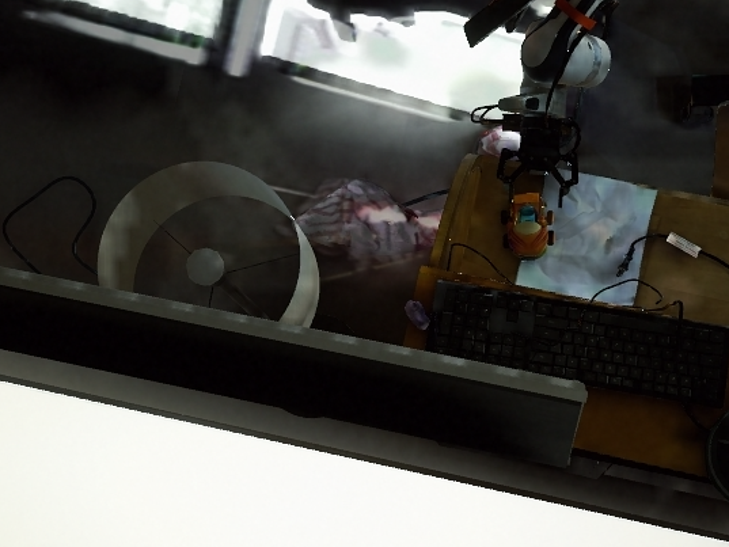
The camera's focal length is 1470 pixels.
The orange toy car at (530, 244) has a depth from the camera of 2.7 m.
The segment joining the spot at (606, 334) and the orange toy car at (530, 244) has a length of 0.5 m.
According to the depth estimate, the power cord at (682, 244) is 2.7 m from the camera.
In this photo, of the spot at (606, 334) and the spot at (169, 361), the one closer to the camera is the spot at (169, 361).
